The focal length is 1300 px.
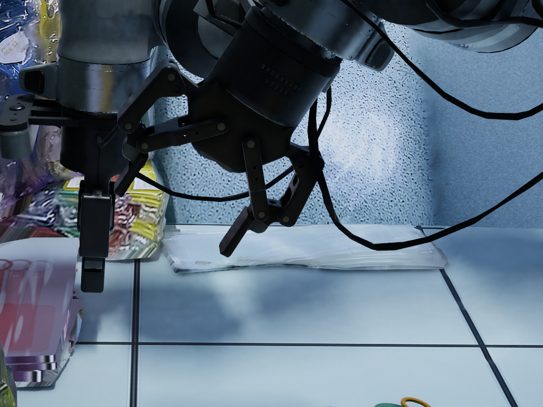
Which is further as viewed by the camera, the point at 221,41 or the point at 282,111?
the point at 221,41

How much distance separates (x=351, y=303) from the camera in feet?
4.516

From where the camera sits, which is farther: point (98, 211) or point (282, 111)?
point (98, 211)

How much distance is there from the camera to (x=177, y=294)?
137.3cm

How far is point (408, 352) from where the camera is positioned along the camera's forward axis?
1.273 metres

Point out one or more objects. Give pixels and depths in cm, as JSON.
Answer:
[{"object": "bagged spatulas", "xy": [17, 377], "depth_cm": 115.6}]

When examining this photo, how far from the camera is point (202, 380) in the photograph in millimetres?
1197

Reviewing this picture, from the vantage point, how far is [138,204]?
4.692 feet

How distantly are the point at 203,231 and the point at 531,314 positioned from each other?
1.295 feet

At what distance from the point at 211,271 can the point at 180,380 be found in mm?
258

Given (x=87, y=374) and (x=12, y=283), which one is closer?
(x=87, y=374)

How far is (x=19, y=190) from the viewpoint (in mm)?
1395

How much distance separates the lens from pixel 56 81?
1.216 meters

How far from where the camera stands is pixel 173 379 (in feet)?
3.921

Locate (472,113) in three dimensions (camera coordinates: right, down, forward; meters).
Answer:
(0.134, -0.060, 0.870)

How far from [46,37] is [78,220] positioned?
245 mm

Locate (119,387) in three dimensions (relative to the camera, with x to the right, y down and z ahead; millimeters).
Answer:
(-137, 166, 1176)

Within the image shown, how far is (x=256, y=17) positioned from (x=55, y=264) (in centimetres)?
52.3
